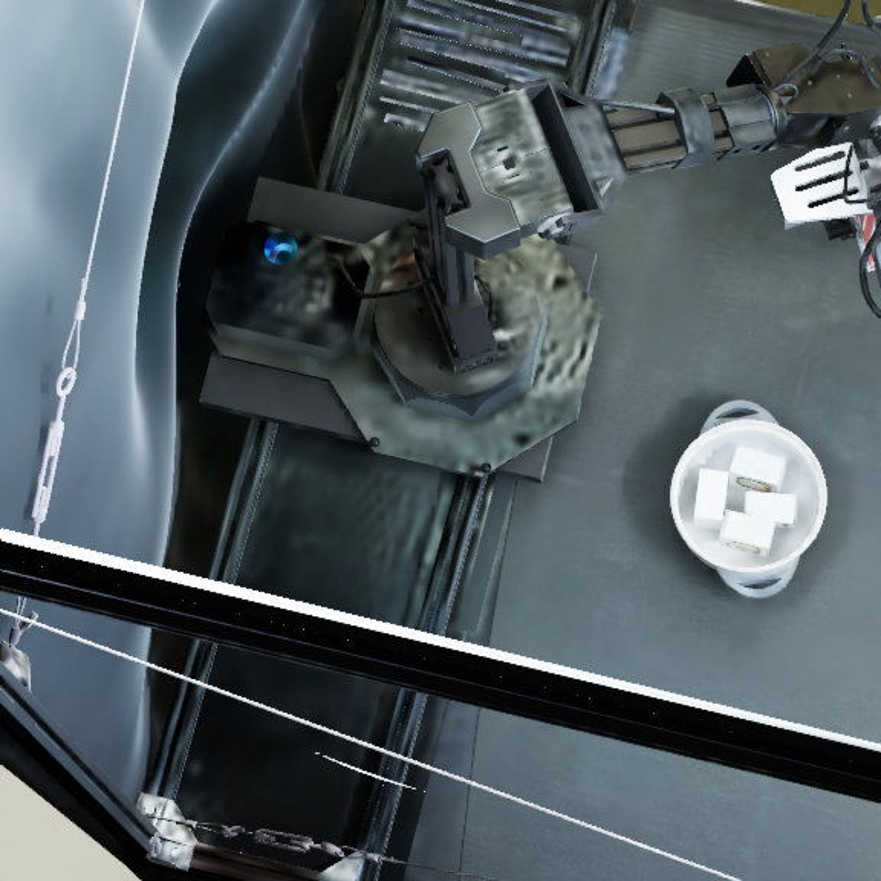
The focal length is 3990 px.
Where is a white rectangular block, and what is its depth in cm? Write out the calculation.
Pixel: (733, 531)
Edges: (722, 527), (772, 539)
Size in pixels = √((772 − 722)² + (539 − 527)²) = 51 px
Physical size ≈ 3.9 cm
Depth = focal length × physical size ÷ size in pixels = 3990 × 3.9 ÷ 51 = 305.1 cm
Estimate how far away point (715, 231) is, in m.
3.11
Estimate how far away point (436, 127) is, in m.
2.63
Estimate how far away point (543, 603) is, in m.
3.05
